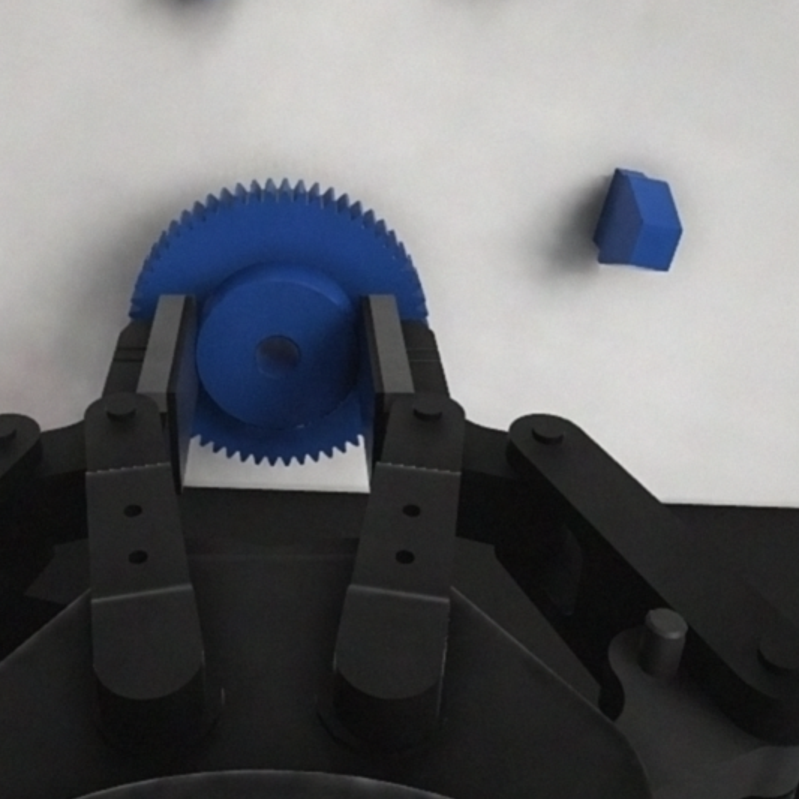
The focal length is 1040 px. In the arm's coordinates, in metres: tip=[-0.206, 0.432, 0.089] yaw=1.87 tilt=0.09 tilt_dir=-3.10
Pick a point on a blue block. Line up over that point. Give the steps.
Blue block: at (640, 207)
Spot straight below the gripper: (274, 266)
Error right in the picture ≈ 0.078 m
Error up in the picture ≈ 0.021 m
Picture right, in the arm's axes = (cos(yaw), sin(yaw)) = (cos(1.87), sin(1.87)) = (-0.295, 0.956)
Picture up, in the arm's axes = (-sin(yaw), cos(yaw)) = (-0.956, -0.295)
Move = error right · picture right + error up · picture up = 0.078 · (-0.295, 0.956) + 0.021 · (-0.956, -0.295) = (-0.043, 0.068) m
New position = tip + move = (-0.206, 0.432) + (-0.043, 0.068) = (-0.249, 0.500) m
Distance to move = √((-0.043)² + 0.068²) = 0.080 m
Already lined up (within 0.02 m)? 0.080 ≥ 0.02, so no
